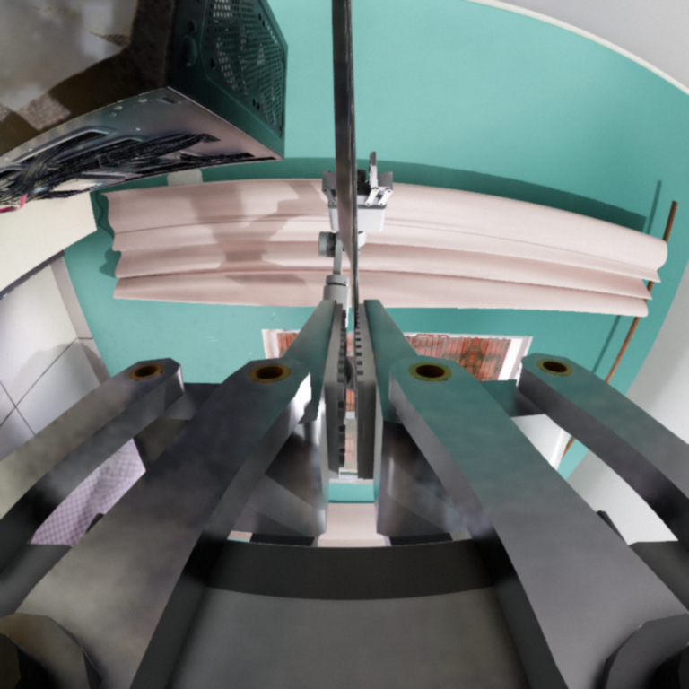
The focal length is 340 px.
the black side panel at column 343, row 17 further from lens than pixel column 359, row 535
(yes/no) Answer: no
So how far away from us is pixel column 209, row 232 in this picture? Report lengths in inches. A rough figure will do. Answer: about 34 in
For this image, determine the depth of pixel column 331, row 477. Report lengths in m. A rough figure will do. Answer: about 0.06 m
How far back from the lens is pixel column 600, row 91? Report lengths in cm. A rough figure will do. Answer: about 62 cm
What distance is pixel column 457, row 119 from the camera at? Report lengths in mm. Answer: about 753 mm
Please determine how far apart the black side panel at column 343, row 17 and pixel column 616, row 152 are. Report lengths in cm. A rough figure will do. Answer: about 121 cm
